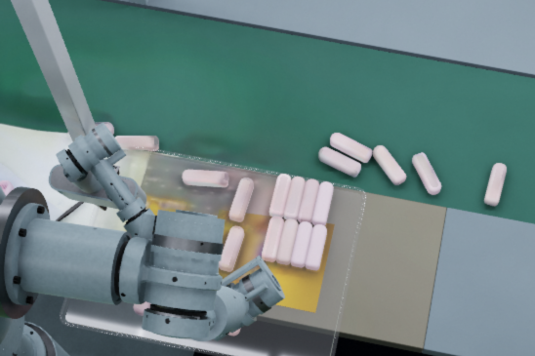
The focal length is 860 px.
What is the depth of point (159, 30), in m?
1.980
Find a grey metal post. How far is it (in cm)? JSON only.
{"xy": [63, 78], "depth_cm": 158.5}
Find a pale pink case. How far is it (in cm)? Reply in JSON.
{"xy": [331, 157], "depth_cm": 184.4}
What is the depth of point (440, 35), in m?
1.970
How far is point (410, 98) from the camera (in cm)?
192.6
